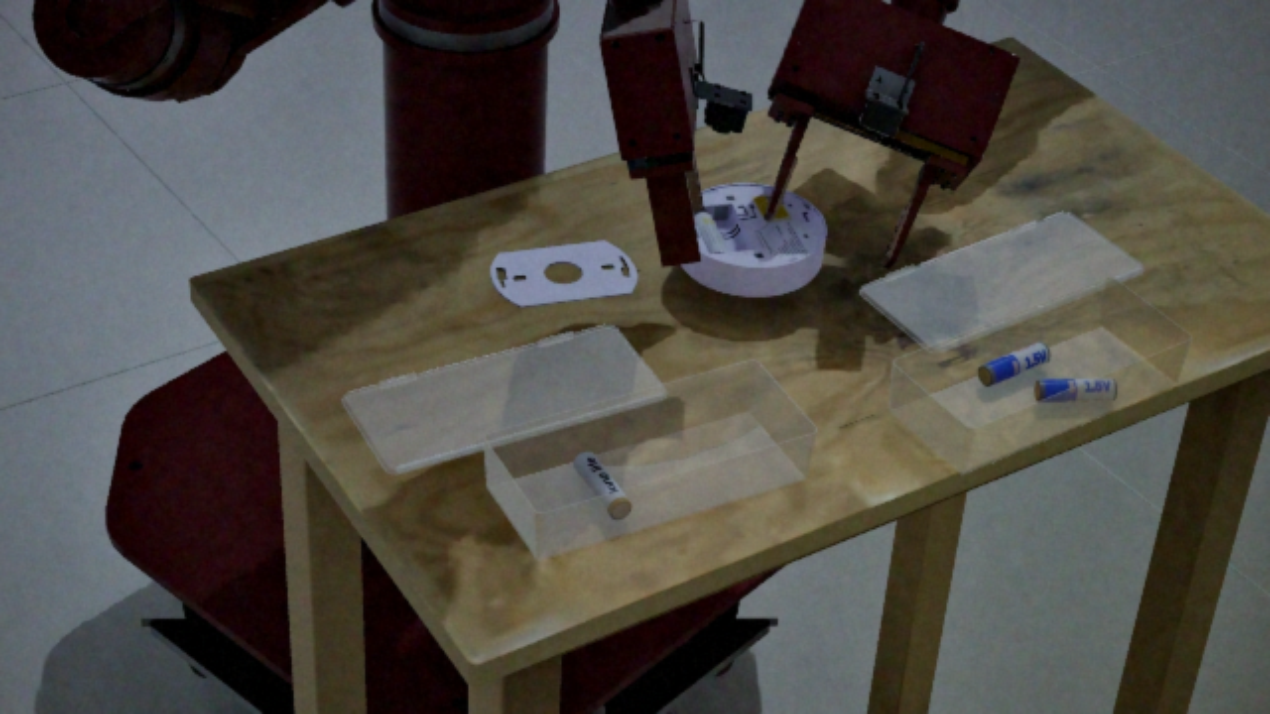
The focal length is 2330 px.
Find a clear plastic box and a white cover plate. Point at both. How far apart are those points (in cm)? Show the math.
Clear plastic box: pixel (1090, 322), depth ≈ 148.6 cm
White cover plate: pixel (532, 292), depth ≈ 149.4 cm
Difference across the image ≈ 35.7 cm
Depth difference = 149.4 − 148.6 = 0.8 cm
Total distance = √(difference across the image² + depth difference²) = √(35.7² + 0.8²) = 35.7 cm
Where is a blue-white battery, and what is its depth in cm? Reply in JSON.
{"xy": [991, 375], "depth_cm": 142.8}
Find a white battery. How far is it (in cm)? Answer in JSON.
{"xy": [592, 475], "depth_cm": 133.3}
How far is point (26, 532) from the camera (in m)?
2.324
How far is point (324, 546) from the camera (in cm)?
157.9
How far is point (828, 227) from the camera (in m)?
1.575
